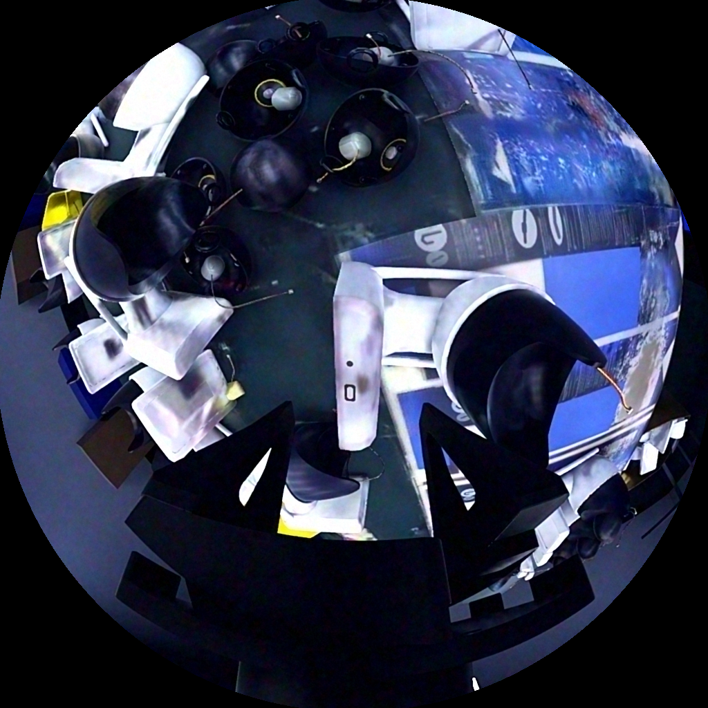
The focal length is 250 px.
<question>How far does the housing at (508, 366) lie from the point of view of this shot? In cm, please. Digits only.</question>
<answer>14.4</answer>
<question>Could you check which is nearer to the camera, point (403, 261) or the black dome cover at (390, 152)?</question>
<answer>black dome cover at (390, 152)</answer>
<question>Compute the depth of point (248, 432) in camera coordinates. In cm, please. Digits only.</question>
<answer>7.6</answer>
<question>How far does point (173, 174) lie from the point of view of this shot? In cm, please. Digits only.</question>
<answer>16.6</answer>
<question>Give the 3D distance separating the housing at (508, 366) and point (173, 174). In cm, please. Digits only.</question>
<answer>36.4</answer>
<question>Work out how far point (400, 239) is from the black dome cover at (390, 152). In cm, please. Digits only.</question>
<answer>8.3</answer>
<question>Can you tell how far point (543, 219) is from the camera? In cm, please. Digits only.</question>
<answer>16.8</answer>
